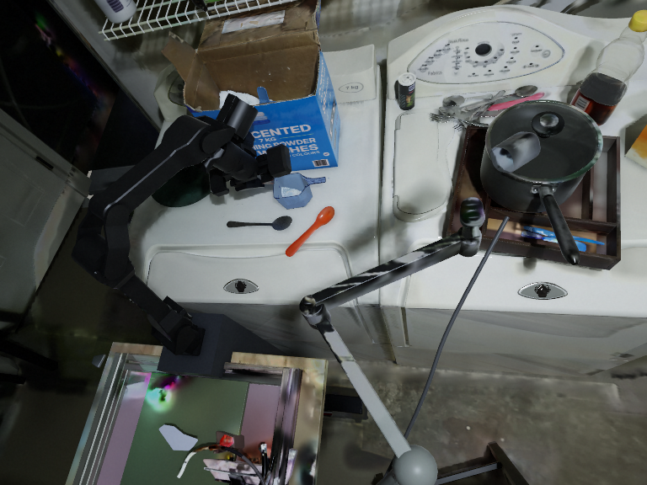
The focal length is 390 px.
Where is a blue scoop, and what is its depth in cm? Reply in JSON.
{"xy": [291, 183], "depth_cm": 97.4}
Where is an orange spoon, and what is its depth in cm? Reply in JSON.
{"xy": [327, 211], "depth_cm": 94.5}
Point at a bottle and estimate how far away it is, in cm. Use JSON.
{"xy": [623, 56], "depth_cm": 74.7}
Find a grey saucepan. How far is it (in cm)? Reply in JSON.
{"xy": [505, 189], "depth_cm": 74.4}
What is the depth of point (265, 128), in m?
0.880
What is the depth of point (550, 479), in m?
1.344
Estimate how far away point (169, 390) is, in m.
0.940
